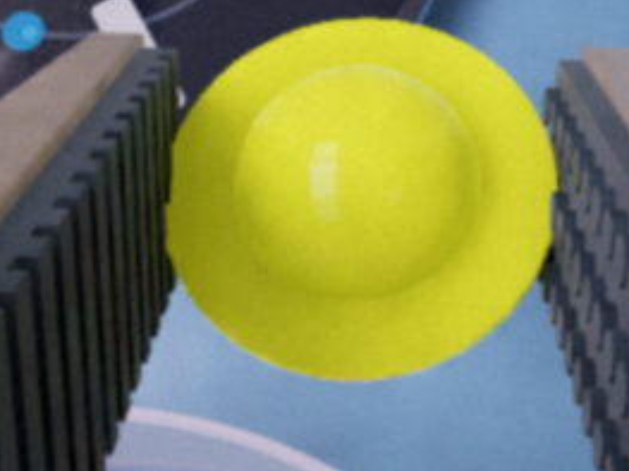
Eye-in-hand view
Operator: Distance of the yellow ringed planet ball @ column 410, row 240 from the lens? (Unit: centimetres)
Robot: Maybe 8.9 cm.
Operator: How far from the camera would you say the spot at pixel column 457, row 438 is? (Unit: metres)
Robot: I'd say 0.178 m.
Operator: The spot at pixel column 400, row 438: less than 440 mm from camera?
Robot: Yes
